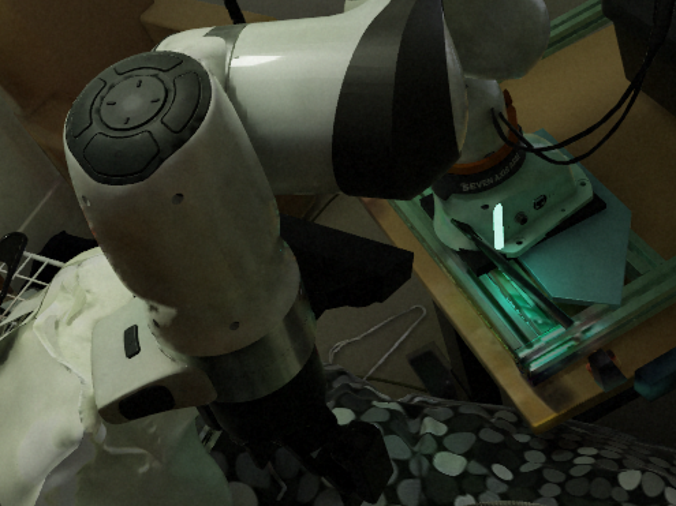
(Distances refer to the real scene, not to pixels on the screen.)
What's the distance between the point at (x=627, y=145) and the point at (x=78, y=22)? 1.50 meters
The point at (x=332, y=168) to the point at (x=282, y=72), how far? 0.05 meters
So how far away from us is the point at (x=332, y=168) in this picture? 0.42 meters
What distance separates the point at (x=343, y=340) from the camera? 2.20 meters
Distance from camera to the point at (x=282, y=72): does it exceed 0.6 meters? No
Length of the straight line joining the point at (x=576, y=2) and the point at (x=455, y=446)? 1.50 meters
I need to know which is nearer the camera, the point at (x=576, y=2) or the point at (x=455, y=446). The point at (x=455, y=446)
